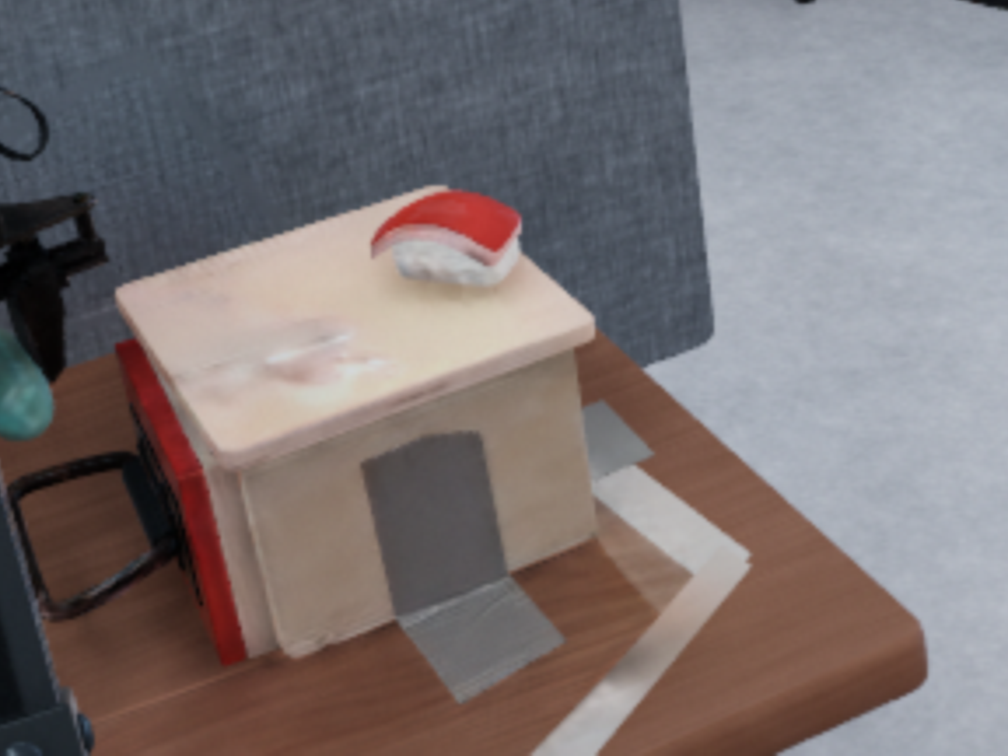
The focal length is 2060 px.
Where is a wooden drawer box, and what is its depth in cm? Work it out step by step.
Location: (488, 453)
Edge pixels: (248, 514), (573, 360)
Apparent size = √((573 - 248)² + (514 - 360)²) = 360 px
Physical size ≈ 13.8 cm
Depth = focal length · physical size / apparent size = 2060 · 13.8 / 360 = 79.0 cm
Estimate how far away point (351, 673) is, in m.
0.785
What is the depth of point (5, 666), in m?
0.426
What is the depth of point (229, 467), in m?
0.747
